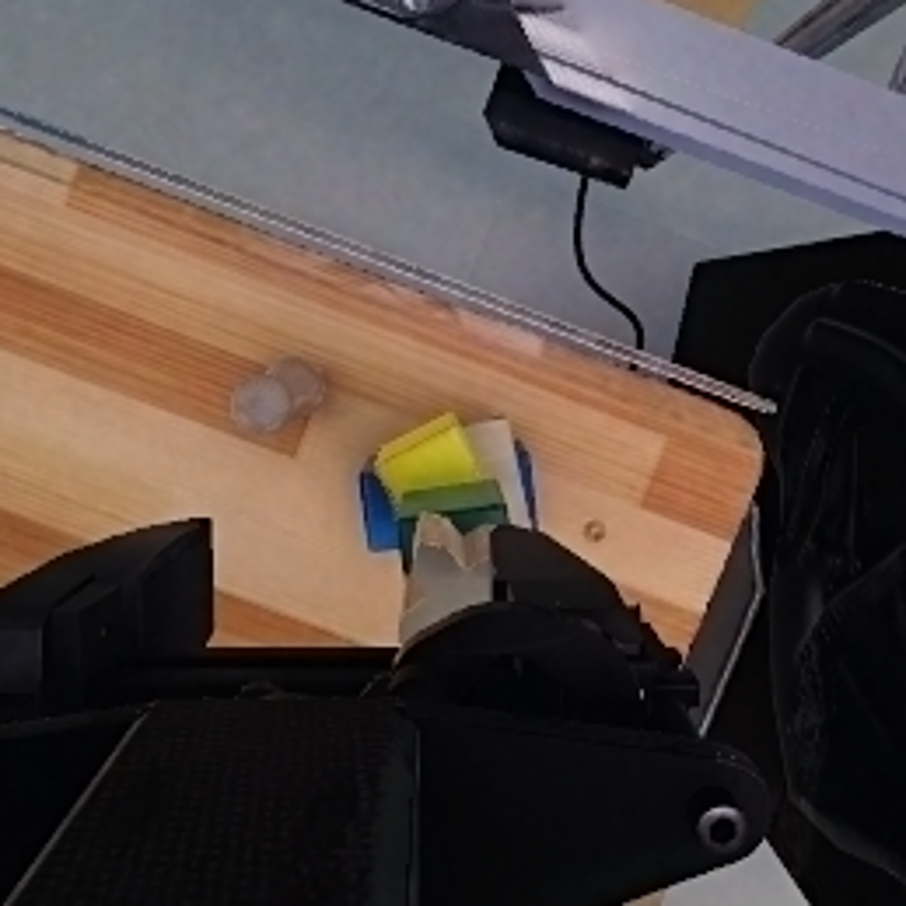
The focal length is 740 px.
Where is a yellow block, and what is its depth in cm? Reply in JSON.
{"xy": [414, 470], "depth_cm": 22.1}
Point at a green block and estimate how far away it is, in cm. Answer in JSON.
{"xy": [466, 501], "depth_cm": 19.9}
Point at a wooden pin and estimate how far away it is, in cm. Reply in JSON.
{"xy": [285, 404], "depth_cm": 23.2}
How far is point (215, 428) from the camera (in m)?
0.288
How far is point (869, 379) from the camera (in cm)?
40.1
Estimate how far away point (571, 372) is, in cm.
28.7
